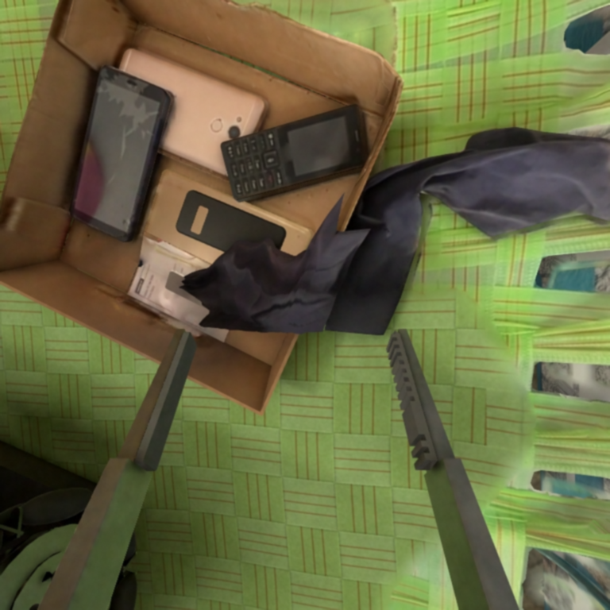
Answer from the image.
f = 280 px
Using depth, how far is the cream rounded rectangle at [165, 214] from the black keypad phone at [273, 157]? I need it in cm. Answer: 13.0
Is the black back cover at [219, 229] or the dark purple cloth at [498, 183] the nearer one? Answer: dark purple cloth
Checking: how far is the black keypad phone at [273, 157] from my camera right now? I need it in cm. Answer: 27.2
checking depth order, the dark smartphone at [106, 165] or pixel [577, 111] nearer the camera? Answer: pixel [577, 111]
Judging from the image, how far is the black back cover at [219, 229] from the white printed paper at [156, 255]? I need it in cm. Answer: 7.8
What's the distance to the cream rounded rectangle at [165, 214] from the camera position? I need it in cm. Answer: 30.0
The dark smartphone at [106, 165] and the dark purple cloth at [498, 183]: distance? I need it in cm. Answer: 36.8
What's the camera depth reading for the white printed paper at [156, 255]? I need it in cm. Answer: 30.6
